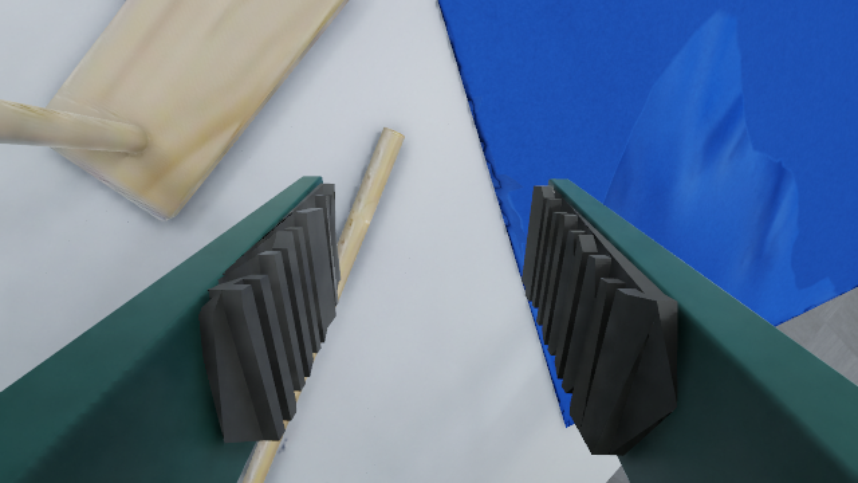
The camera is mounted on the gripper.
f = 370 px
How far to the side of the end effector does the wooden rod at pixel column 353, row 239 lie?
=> left: 5.4 cm
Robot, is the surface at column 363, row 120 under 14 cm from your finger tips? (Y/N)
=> N
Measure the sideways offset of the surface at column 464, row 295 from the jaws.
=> right: 2.6 cm
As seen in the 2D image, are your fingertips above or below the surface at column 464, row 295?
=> above
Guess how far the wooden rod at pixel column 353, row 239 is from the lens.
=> 25.2 cm
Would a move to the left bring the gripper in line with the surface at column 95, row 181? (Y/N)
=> Y
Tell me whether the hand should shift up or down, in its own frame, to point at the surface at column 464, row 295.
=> down
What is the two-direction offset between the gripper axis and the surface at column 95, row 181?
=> left: 20.7 cm, down: 3.1 cm
